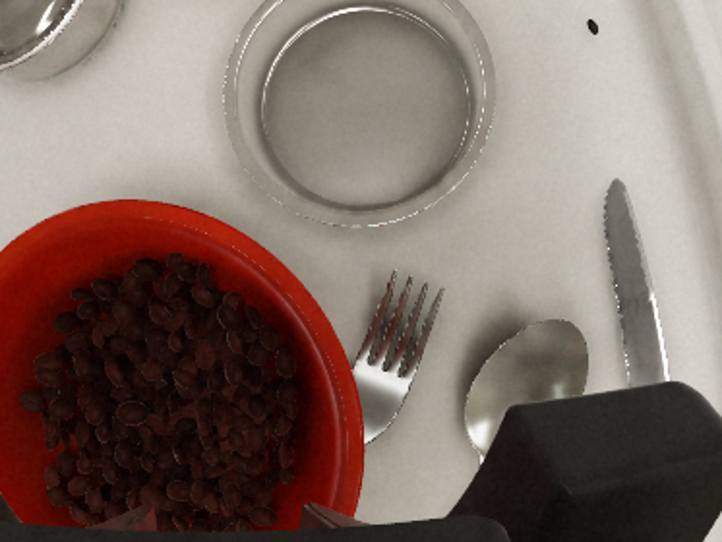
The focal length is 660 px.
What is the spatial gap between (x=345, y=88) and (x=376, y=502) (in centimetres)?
16.5

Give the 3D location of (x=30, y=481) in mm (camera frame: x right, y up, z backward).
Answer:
(-131, -92, -242)

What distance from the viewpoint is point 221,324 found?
0.237 m

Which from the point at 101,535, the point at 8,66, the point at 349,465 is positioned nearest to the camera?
the point at 101,535

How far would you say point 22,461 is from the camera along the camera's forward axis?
243mm

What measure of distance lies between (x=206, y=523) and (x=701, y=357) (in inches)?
8.09

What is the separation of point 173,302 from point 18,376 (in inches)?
3.11

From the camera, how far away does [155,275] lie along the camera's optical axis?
23.9 cm

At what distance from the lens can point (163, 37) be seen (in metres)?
0.268

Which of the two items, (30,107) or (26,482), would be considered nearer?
(26,482)

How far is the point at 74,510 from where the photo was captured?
0.237 metres

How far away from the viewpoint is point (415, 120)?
0.255 m

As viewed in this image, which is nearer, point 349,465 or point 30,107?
point 349,465

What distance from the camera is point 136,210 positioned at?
0.209m

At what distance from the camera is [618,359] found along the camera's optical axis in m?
0.247

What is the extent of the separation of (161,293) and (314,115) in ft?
0.305

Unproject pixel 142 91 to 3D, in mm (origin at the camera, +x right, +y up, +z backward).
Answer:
(-94, 78, -269)
